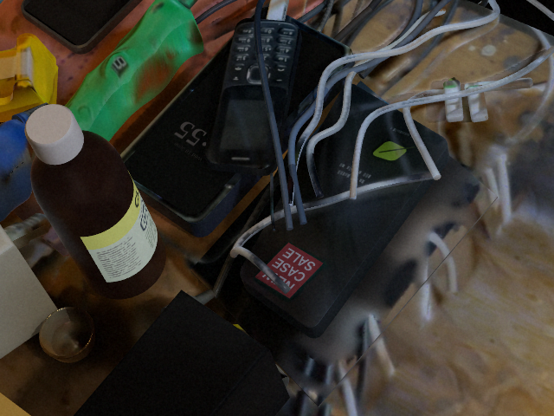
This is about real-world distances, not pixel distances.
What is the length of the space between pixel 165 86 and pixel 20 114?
9.9 cm

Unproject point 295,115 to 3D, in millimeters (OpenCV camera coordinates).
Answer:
(12, -60, 1045)

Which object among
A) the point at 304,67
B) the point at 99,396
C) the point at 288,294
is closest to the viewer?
the point at 99,396

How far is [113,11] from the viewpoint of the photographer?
113.7cm

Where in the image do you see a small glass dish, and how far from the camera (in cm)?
(74,337), 101.2 cm

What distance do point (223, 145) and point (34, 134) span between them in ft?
0.567

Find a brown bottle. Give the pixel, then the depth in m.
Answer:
(111, 240), 0.956 m

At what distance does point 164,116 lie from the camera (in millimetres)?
1062

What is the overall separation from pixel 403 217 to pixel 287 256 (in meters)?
0.078

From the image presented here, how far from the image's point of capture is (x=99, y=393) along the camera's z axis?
908mm

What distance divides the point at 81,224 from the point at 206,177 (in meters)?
0.124

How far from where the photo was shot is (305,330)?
0.979 meters

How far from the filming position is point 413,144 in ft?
3.354

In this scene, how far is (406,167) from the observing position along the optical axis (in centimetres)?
101.5

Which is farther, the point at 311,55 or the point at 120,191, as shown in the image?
the point at 311,55

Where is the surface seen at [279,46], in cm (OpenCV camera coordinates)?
(0.1, -10.7, 106.2)

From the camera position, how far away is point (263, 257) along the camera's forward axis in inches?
39.40

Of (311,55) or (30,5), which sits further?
(30,5)

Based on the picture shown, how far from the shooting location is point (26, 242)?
1.022 meters
